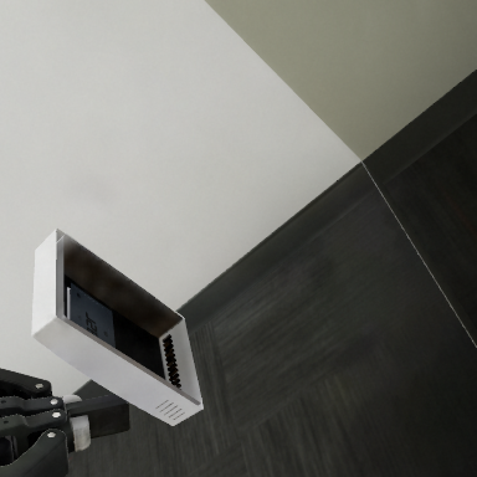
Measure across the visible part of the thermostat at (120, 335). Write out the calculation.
Real span ≈ 12.6 cm
Endpoints: (35, 275), (199, 391)
Span in pixels = sqrt((199 - 35)^2 + (391 - 275)^2) = 201 px
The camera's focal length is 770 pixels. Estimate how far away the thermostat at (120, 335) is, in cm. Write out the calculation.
Distance = focal length * real span / span in pixels = 770 * 12.6 / 201 = 48.3 cm
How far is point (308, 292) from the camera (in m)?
1.992
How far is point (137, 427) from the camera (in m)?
2.202
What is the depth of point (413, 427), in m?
1.541
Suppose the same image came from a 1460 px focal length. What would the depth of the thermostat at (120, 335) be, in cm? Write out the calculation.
Distance = focal length * real span / span in pixels = 1460 * 12.6 / 201 = 91.5 cm
